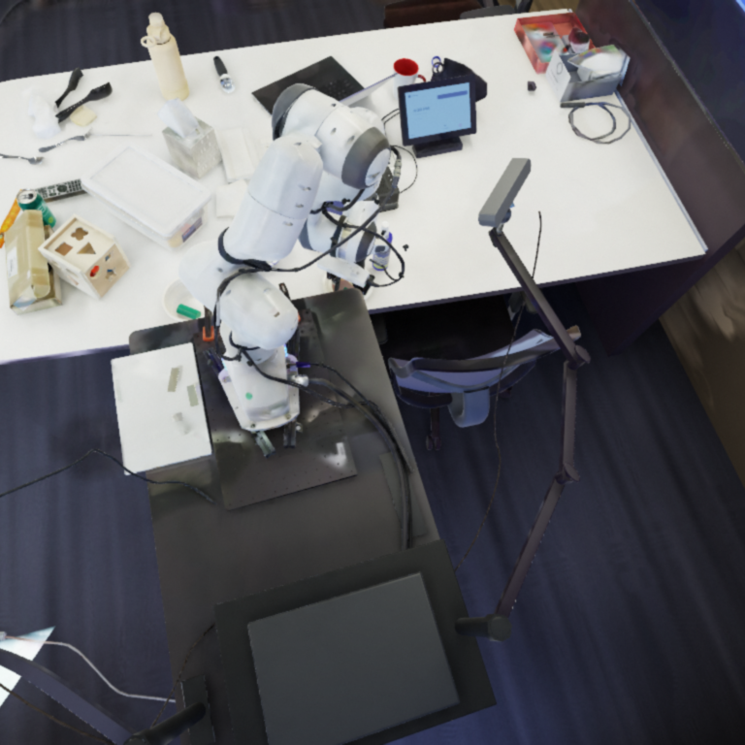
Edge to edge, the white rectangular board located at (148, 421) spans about 0.19 meters.
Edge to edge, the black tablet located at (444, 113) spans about 0.26 meters.
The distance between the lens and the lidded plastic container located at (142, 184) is 1.64 meters.
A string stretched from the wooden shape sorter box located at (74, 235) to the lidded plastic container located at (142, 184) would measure 0.24 meters.
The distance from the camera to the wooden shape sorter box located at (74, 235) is 1.58 meters.
